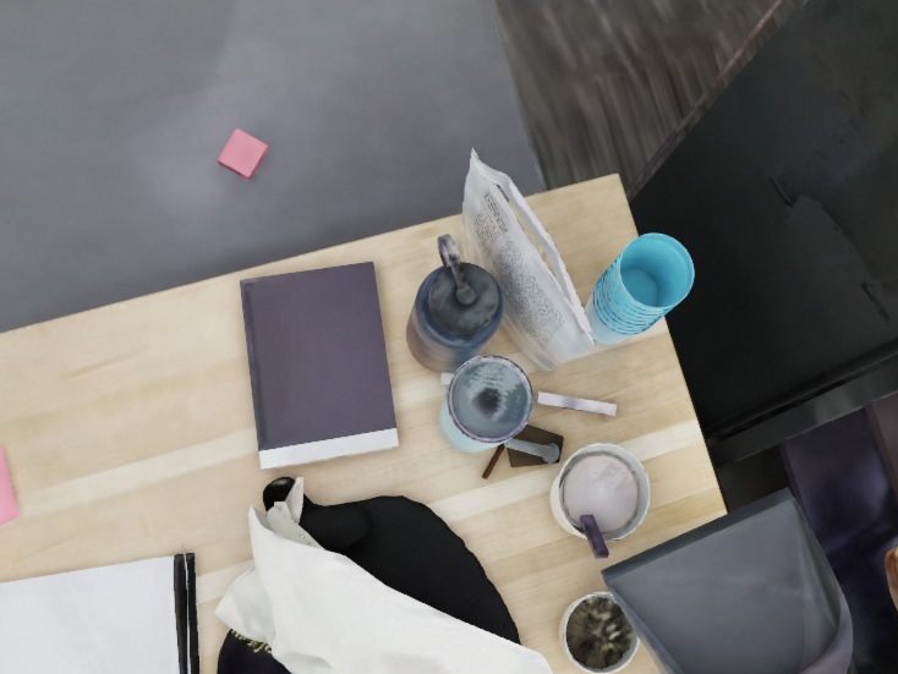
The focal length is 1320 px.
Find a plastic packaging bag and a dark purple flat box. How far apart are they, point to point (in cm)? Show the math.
Plastic packaging bag: pixel (529, 308), depth: about 139.4 cm
Dark purple flat box: pixel (340, 329), depth: about 147.3 cm
Difference across the image: about 21.5 cm
Depth difference = 147.3 - 139.4 = 7.9 cm
Straight-line distance = sqrt(difference across the image^2 + depth difference^2) = sqrt(21.5^2 + 7.9^2) = 22.9 cm
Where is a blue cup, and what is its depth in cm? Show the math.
Position in the image: (661, 268)
Edge pixels: (616, 272), (693, 272)
Size in the image = 693 - 616 = 77 px
True size: about 8.1 cm
Depth = focal length * true size / size in the image = 1320 * 8.1 / 77 = 138.9 cm
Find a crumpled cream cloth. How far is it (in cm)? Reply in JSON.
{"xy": [296, 607], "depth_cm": 125.5}
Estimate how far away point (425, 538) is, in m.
1.420
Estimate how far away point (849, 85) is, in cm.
148.8
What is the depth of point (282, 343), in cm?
145.7
